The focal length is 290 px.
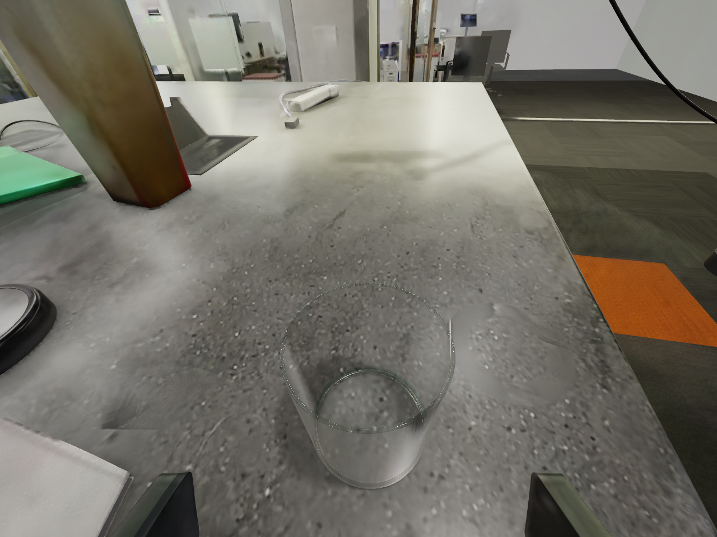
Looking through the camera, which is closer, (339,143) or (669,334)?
(339,143)

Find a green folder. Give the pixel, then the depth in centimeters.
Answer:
(27, 178), 51.3 centimeters

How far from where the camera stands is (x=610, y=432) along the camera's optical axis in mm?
187

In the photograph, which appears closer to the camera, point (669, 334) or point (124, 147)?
point (124, 147)

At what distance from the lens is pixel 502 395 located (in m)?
0.208

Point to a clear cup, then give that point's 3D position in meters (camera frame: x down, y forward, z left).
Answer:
(394, 362), at (0.066, 0.207, -0.025)

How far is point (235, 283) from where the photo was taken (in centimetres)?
30.7

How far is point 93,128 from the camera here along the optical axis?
0.367 m

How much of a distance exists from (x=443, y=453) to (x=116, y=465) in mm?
203

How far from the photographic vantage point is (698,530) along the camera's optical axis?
0.496ft

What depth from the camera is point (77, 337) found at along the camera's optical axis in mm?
260

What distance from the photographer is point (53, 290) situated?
1.013 feet

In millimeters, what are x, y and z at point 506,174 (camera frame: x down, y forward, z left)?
(-156, 488, -244)

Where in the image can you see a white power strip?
[332, 90]

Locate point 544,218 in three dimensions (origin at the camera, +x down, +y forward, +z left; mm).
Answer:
(-64, 380, -240)

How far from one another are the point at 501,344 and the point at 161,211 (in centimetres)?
47.1

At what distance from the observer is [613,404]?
0.200 metres

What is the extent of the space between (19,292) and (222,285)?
0.587ft

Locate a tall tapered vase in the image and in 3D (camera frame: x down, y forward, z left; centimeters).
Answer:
(108, 132), at (-16.9, 36.5, 30.9)

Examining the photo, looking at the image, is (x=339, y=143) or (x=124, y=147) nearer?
(x=124, y=147)

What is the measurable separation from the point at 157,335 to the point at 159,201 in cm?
26.7
